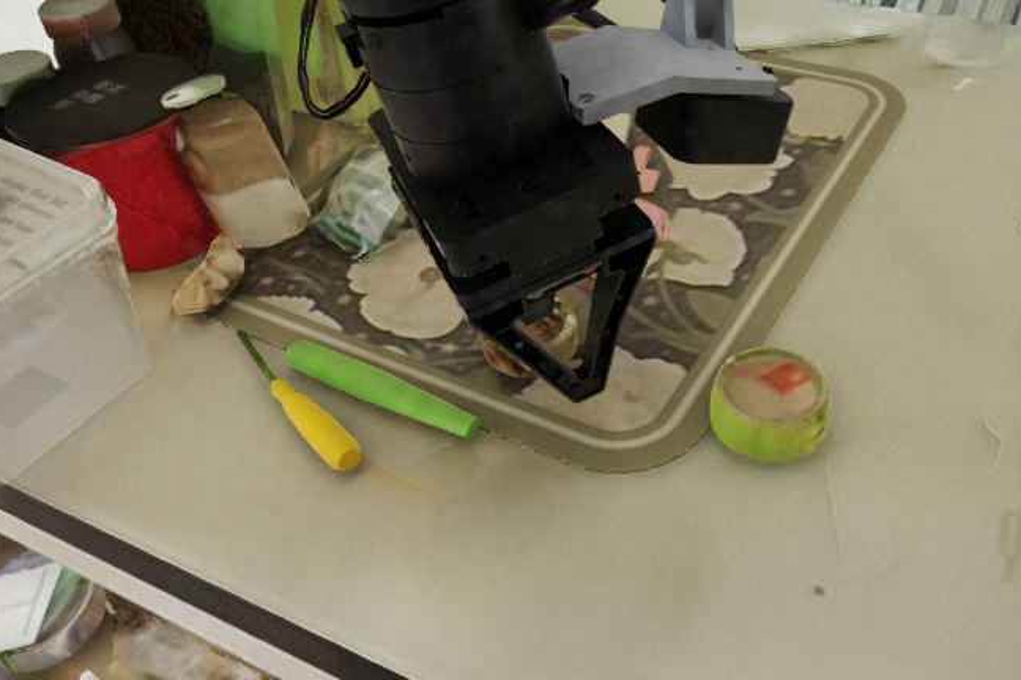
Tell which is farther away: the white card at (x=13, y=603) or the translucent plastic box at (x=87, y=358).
Between the white card at (x=13, y=603) and the translucent plastic box at (x=87, y=358), the one lying at greater depth is the white card.
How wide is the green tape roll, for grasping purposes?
The true width of the green tape roll is 5.0 centimetres.
